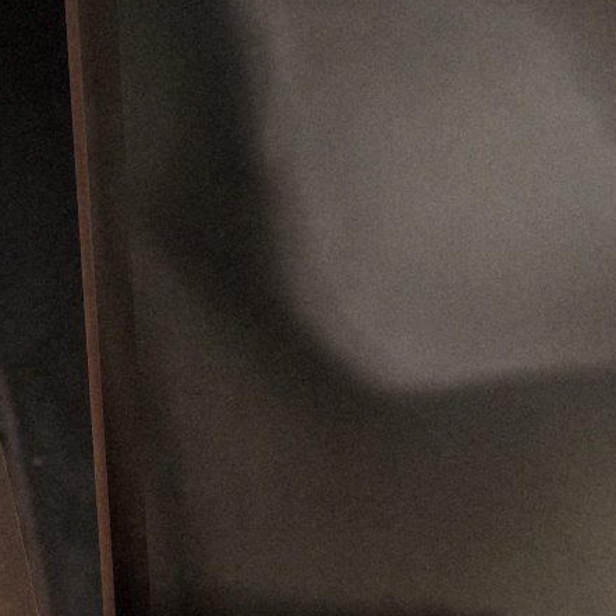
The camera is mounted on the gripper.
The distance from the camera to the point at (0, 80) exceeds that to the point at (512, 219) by 2.7 in.
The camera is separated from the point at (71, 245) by 6.7 in.
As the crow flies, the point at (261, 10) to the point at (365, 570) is 2.3 in.
